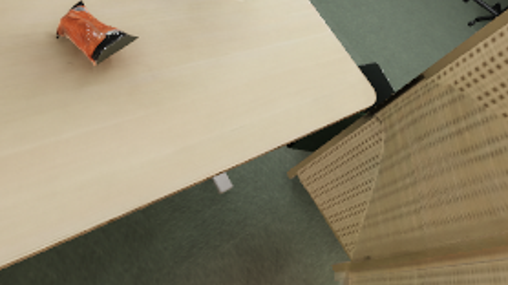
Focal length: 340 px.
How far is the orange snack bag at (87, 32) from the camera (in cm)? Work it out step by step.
Physical size ≈ 13.2 cm
Edge pixels: (62, 16), (116, 51)
Size in pixels = √((116 − 62)² + (51 − 16)²) = 64 px
Depth = focal length × physical size / size in pixels = 340 × 13.2 / 64 = 70.1 cm
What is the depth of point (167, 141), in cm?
68.9
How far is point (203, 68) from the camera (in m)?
0.810
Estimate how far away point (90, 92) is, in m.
0.683
